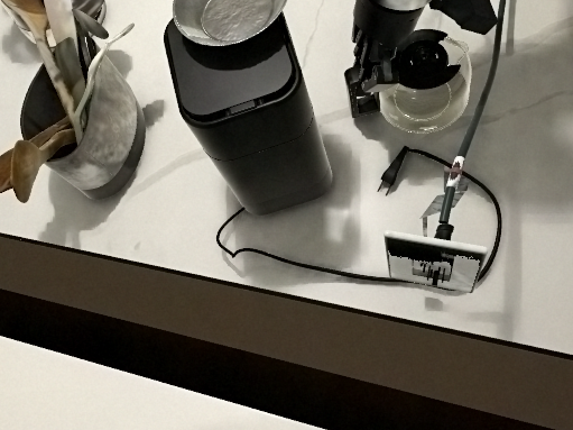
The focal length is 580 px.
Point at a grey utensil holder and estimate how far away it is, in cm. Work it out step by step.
Pixel: (117, 103)
Endpoints: (77, 188), (132, 90)
Span in pixels = sqrt((132 - 77)**2 + (188 - 90)**2) = 112 px
True span ~ 17.8 cm
Distance = focal length * true span / span in pixels = 580 * 17.8 / 112 = 92.2 cm
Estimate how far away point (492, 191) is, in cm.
76.1
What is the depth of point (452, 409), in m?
1.490
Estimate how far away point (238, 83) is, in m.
0.618
